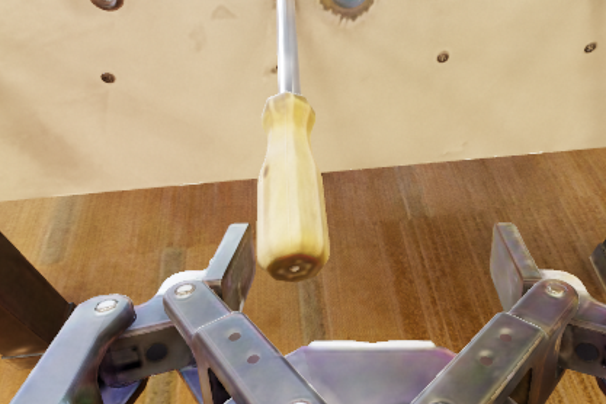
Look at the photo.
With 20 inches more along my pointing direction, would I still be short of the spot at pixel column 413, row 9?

No

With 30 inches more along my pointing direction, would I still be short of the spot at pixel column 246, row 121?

No

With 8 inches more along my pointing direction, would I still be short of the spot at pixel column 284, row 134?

No

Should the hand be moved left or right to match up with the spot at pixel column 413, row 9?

Confirmed: right.

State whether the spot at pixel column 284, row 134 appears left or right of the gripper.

Easy: left.

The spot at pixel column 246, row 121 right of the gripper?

No

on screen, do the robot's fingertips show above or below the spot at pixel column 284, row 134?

The robot's fingertips appear below the spot at pixel column 284, row 134 in the picture.

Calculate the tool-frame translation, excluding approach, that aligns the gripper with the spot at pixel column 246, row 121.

The gripper should go 5.7 inches to the left and 2.5 inches down.

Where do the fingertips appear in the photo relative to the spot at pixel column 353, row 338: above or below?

The fingertips appear above the spot at pixel column 353, row 338 in the photo.

